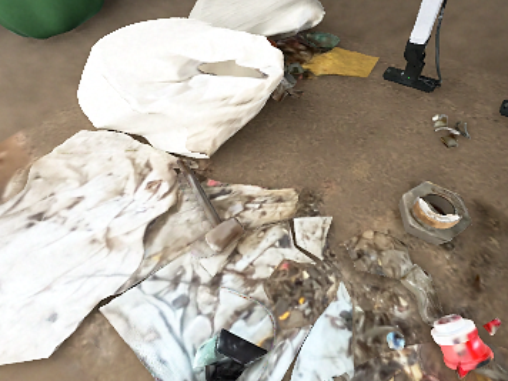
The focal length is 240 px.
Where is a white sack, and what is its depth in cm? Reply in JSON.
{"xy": [191, 107], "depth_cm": 66.0}
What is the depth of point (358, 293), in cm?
55.8
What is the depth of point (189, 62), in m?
0.731
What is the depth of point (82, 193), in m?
0.723
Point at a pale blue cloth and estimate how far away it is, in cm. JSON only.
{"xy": [174, 314], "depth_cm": 53.6}
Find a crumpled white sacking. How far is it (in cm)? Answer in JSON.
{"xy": [6, 298], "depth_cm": 58.3}
